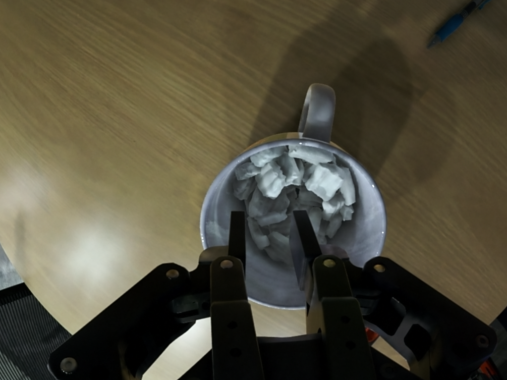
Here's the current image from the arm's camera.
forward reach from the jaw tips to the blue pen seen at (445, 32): 99 mm.
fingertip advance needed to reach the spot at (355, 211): 71 mm.
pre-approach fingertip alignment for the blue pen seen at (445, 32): Right by 169 mm, then up by 122 mm.
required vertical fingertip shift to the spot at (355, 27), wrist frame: Up by 115 mm.
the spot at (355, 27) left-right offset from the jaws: Right by 86 mm.
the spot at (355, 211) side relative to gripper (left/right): Right.
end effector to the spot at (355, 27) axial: 124 mm.
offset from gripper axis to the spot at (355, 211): Right by 80 mm, then down by 35 mm.
